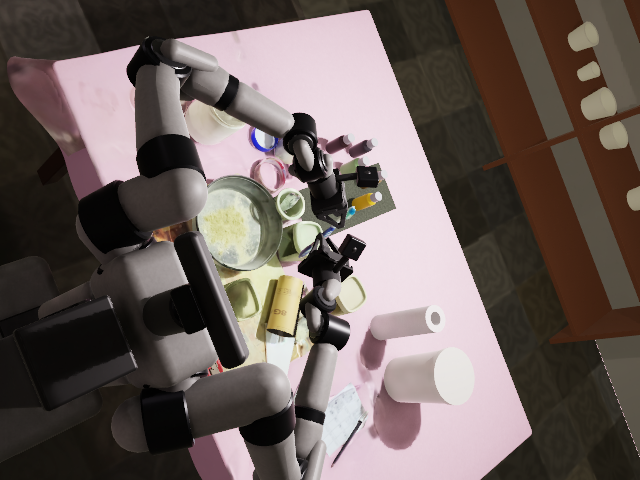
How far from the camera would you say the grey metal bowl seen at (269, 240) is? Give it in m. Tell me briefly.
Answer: About 1.69 m from the camera.
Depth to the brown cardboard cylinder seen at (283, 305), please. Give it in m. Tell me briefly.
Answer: Close to 1.64 m.
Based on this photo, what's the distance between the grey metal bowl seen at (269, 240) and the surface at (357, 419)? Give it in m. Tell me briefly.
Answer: Somewhere around 0.51 m.
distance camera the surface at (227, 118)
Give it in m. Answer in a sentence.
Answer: The surface at (227, 118) sits about 1.67 m away.
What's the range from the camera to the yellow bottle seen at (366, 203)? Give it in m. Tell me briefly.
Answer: Roughly 1.86 m from the viewpoint.
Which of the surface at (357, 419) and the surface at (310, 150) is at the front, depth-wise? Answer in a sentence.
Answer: Pretty sure it's the surface at (310, 150).
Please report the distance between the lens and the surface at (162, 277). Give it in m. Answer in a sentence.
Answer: I'd estimate 0.97 m.
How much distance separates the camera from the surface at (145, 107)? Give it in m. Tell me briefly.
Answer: Somewhere near 1.01 m.
